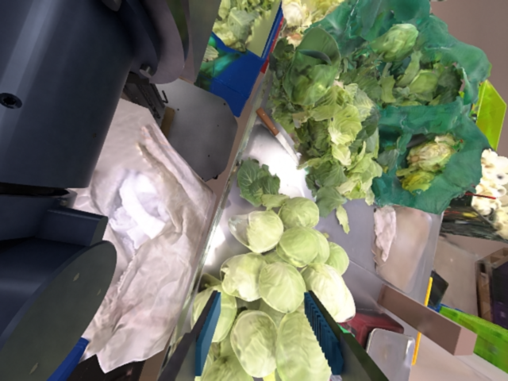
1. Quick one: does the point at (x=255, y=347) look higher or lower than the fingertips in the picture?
Lower.
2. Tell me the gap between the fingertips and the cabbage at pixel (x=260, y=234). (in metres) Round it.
0.29 metres.
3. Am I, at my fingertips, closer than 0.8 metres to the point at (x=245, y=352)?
Yes.
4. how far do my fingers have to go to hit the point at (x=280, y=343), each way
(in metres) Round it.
Right: 0.05 metres; down: 0.22 metres; forward: 0.23 metres.
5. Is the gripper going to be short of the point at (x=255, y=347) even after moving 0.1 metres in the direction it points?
Yes.
